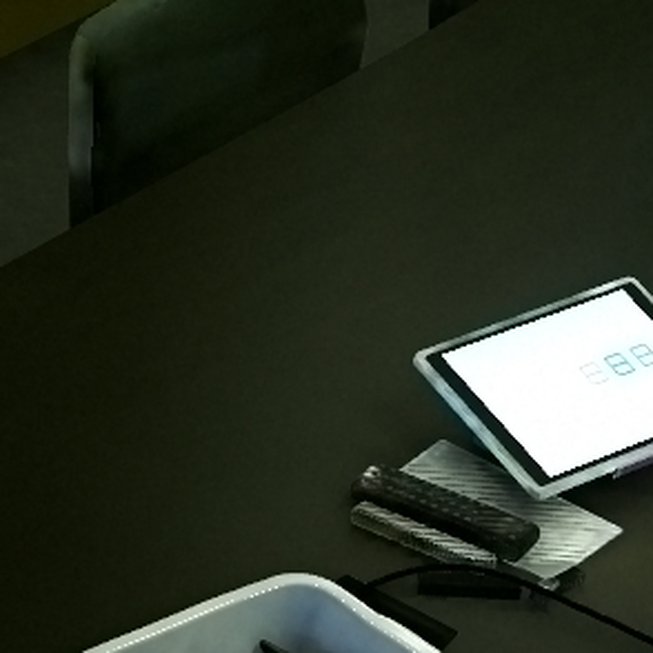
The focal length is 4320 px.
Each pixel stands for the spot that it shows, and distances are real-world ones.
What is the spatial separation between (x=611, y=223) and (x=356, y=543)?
0.637m

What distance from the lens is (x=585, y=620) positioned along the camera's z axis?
352.3 centimetres

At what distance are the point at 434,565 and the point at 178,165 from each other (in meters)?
0.835

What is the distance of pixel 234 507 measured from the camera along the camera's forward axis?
3.620 m

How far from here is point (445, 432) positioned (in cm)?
375.5

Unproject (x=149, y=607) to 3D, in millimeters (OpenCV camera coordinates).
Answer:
(-142, 226, 3481)

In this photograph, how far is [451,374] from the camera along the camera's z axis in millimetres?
3680

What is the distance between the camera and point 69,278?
12.862 feet

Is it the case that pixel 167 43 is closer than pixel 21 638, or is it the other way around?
pixel 21 638

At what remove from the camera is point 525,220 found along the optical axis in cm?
409.5

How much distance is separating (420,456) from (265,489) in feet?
0.491

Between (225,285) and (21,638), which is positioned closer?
(21,638)

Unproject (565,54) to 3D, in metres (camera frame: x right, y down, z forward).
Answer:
(0.243, -0.277, 4.405)

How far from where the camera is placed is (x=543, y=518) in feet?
11.960

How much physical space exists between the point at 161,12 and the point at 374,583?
817 mm

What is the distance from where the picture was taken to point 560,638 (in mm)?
3498

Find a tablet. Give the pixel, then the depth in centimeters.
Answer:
(571,403), 369.7 centimeters

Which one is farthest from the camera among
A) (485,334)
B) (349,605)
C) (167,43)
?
(167,43)
